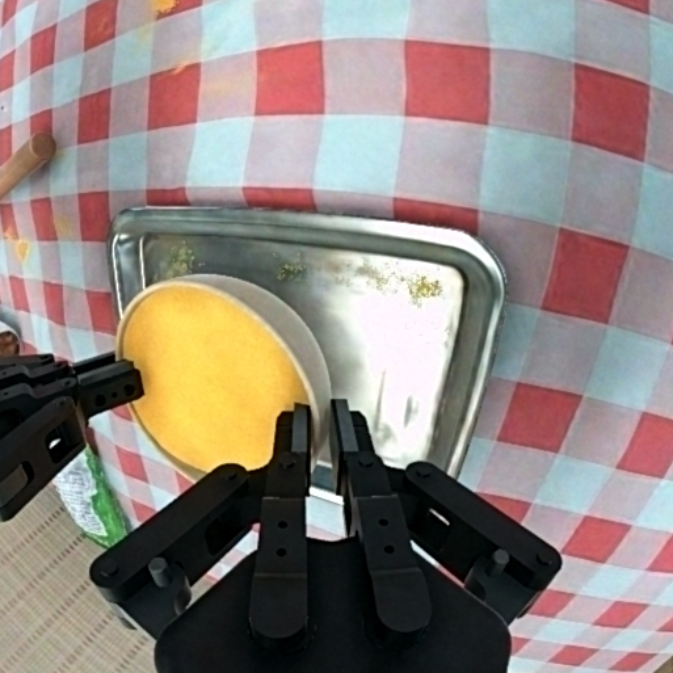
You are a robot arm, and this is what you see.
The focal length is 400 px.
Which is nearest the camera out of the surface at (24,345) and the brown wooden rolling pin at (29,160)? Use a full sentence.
Of the surface at (24,345) and the brown wooden rolling pin at (29,160), nearest the camera position is the brown wooden rolling pin at (29,160).
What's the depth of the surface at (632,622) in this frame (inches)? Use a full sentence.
The surface at (632,622) lies at roughly 8.3 inches from the camera.
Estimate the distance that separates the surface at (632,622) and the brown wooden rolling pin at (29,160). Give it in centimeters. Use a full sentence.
The straight-line distance between the surface at (632,622) and the brown wooden rolling pin at (29,160) is 62.8 centimeters.
